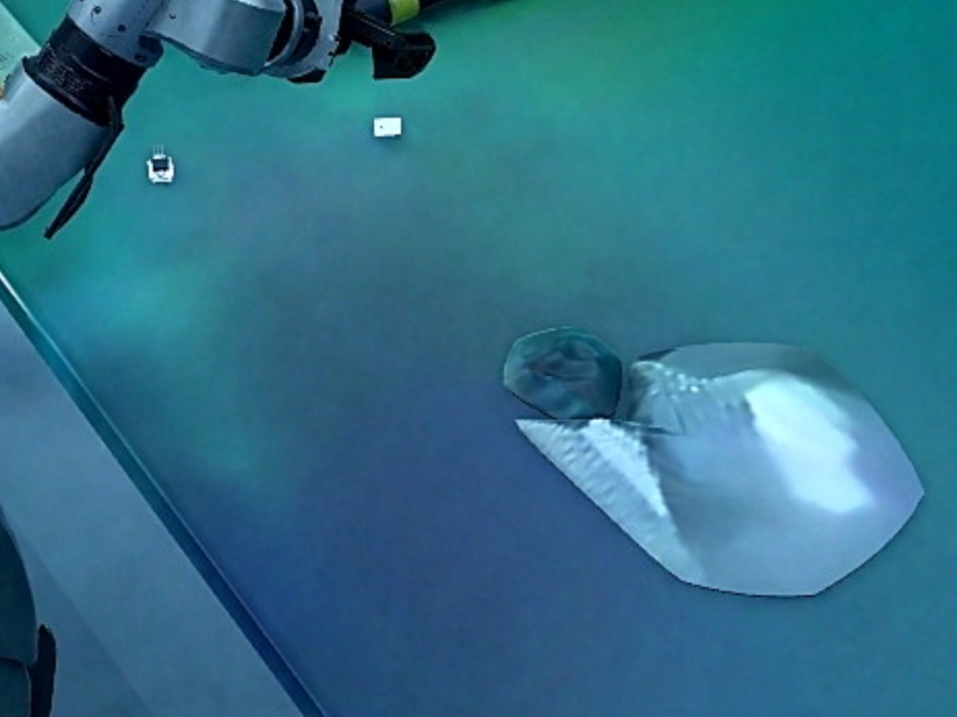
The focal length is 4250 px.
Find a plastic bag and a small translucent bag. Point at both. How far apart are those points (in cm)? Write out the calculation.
Plastic bag: pixel (714, 455), depth ≈ 250.2 cm
Small translucent bag: pixel (546, 383), depth ≈ 256.0 cm
Offset in the image plane ≈ 10.4 cm
Depth offset = 256.0 - 250.2 = 5.8 cm
Straight-line distance = √(offset in the image plane² + depth offset²) = √(10.4² + 5.8²) = 11.9 cm
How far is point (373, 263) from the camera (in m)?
2.650
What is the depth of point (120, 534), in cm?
345.9
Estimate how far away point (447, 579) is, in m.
2.465
